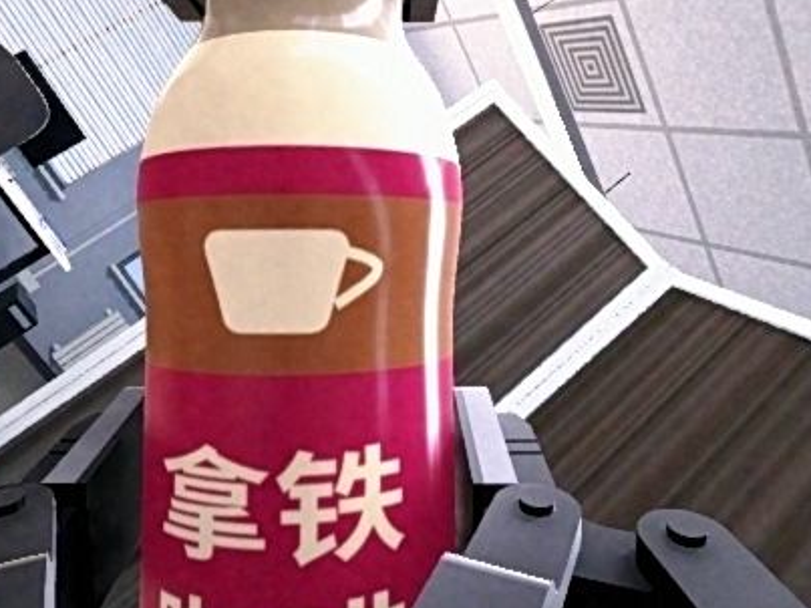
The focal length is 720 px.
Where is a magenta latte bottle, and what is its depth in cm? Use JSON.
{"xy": [244, 478], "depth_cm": 10.4}
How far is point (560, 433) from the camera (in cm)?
111.5
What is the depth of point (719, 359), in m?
1.116
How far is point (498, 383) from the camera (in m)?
1.197
